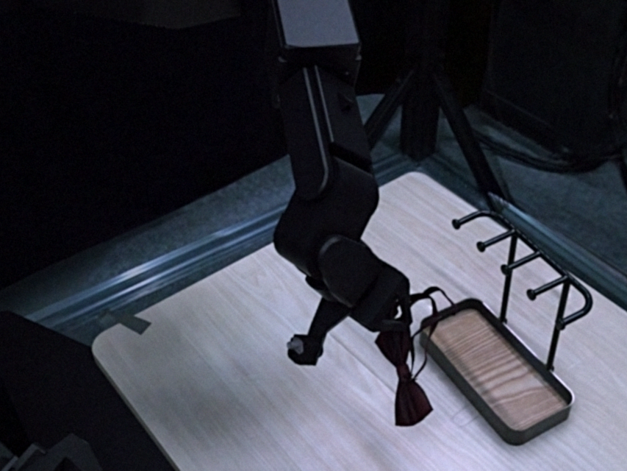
Does the gap between the lens and the black hook rack at column 470, row 352 exceed 50cm? Answer yes or no.
Answer:
yes
Give me the depth of the spot at pixel column 40, row 305. (Unit: centimetres)
Answer:
roughly 203cm
Estimate how far from the lens the spot at pixel column 379, row 402 is. (Unit: centimetres)
Answer:
roughly 99cm
